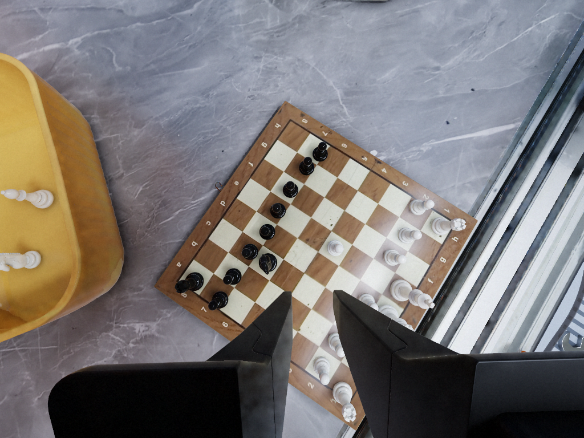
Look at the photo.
Q1. camera to the white pawn at pixel column 390, row 258 distance pls
Use m. Tell me briefly.
A1. Maybe 0.209 m.

Q2. Where along the depth axis is the spot at pixel column 234, row 306, counting from the camera in m? Answer in a sentence.
A2. I'd estimate 0.214 m.

Q3. Who's closer to the camera, the spot at pixel column 224, row 278 or the spot at pixel column 534, row 118? Answer in a sentence.
A3. That's the spot at pixel column 224, row 278.

Q4. Give me the range from the camera to the spot at pixel column 212, row 275. Use m. Tell me briefly.
A4. Close to 0.217 m.

Q5. What distance separates the spot at pixel column 250, row 174 from the camera in m? Tell me briefly.
A5. Roughly 0.227 m.

Q6. I'm wondering how far the spot at pixel column 32, row 58 is from the white pawn at pixel column 390, row 258. Use m. Answer in a sentence.
A6. It comes to 0.471 m.

